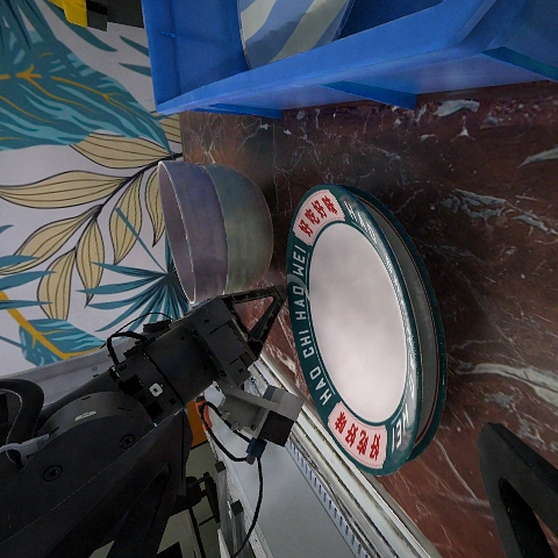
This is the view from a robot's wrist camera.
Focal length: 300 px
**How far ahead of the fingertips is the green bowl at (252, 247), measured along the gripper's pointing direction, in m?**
Approximately 0.220 m.

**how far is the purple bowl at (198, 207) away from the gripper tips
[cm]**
23.8 cm.

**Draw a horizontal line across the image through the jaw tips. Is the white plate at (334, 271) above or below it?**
In the image, the white plate at (334, 271) is above the jaw tips.

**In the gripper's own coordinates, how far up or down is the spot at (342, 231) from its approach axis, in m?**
Shift 0.022 m up.

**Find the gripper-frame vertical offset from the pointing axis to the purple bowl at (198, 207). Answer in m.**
Go 0.026 m up.

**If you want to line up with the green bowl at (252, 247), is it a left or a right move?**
Left, that's it.

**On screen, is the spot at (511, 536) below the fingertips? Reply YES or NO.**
YES.

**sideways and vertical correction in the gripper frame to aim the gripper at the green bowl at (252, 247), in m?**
It's 0.083 m left and 0.018 m down.

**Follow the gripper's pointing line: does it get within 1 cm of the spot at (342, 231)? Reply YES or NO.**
NO.

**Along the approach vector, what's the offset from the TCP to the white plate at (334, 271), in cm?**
15.6 cm.

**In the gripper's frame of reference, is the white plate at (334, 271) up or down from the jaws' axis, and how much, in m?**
You'd move 0.015 m down.

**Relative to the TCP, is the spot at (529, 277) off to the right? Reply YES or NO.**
YES.

